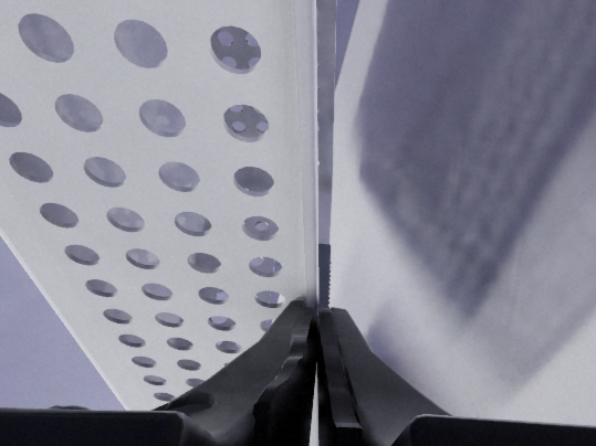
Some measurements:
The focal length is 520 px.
(1) Say which is nearer to the lens: the point at column 292, row 365 or the point at column 135, row 399.
Solution: point at column 292, row 365
(2) Is the distance from the camera to the point at column 572, row 361 smaller than the distance from the camera to the point at column 117, row 119? Yes or no?
Solution: No.
(3) How do the point at column 443, row 413 and the point at column 155, row 166 compare, which is closer to the camera?
Solution: point at column 443, row 413
(4) How much distance separates the camera from the point at column 375, row 141 (centimetres)?
Solution: 36.2
(5) dist the point at column 375, row 141 to the point at column 155, row 166 (centimetres)?
Solution: 26.8
